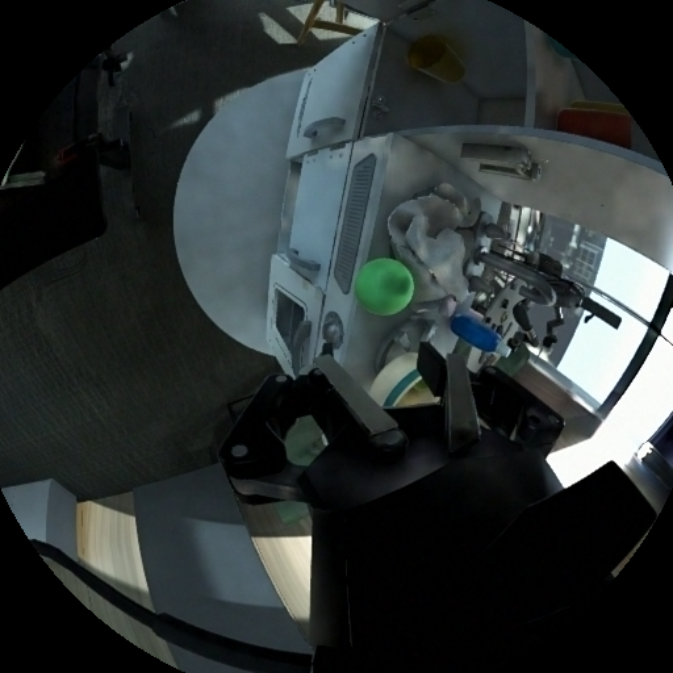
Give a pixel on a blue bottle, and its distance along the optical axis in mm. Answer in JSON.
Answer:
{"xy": [472, 334], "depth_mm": 419}

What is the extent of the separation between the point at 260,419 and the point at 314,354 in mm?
364

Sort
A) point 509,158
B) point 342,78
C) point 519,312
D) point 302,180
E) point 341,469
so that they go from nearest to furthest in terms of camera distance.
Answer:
1. point 341,469
2. point 509,158
3. point 342,78
4. point 302,180
5. point 519,312

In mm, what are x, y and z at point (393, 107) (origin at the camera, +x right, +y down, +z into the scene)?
(88, -352, 271)

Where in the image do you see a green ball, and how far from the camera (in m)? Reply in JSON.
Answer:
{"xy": [380, 285], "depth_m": 0.254}

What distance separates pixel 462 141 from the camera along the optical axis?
0.184m

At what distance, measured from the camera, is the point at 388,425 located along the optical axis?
0.247 ft

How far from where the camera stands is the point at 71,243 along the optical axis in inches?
10.75

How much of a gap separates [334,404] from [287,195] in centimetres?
58.7

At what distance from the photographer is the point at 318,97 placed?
34.2 centimetres

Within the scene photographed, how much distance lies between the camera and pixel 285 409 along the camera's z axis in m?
0.115

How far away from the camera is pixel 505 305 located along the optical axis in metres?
1.590

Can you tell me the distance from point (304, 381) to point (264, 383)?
0.021 metres

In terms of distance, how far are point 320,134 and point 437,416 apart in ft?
1.563

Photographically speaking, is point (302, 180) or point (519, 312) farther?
point (519, 312)

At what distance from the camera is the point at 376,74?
22.8 centimetres

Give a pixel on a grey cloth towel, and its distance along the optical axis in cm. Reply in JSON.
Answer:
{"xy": [435, 216], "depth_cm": 30.4}

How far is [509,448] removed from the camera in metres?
0.071

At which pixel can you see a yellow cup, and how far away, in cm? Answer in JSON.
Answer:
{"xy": [438, 67], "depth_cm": 20.6}

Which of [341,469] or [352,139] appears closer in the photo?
[341,469]

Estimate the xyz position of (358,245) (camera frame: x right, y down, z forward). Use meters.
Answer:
(0.028, -0.117, 0.309)
